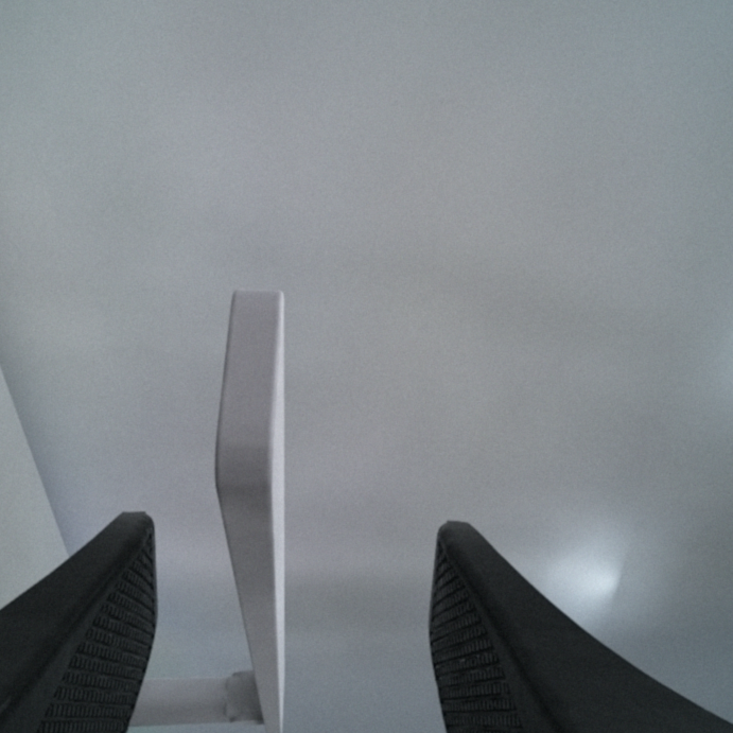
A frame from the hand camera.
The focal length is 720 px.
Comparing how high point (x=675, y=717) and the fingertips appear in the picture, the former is lower.
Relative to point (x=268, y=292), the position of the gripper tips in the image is lower.
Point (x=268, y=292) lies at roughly 12 cm from the camera.
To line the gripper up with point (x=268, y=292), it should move 0 cm to the left and 4 cm up.
